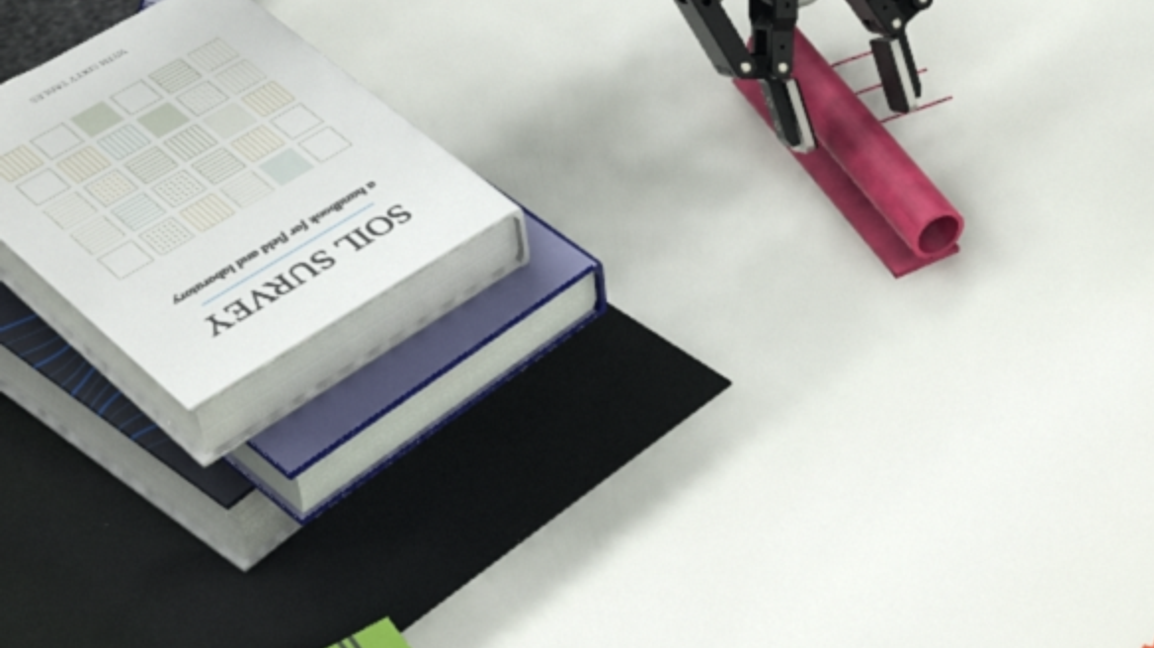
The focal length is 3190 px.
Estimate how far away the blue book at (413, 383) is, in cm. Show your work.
Physical size ≈ 18.2 cm
Opposite edges: (285, 511), (564, 235)
Size in pixels = √((564 − 285)² + (511 − 235)²) = 392 px
Depth = focal length × physical size / size in pixels = 3190 × 18.2 / 392 = 148.1 cm
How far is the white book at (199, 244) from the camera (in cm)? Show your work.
Physical size ≈ 18.5 cm
Opposite edges: (90, 363), (353, 78)
Size in pixels = √((353 − 90)² + (363 − 78)²) = 388 px
Depth = focal length × physical size / size in pixels = 3190 × 18.5 / 388 = 152.1 cm
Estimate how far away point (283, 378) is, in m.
1.384
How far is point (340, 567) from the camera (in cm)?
143.8
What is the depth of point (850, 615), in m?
1.408
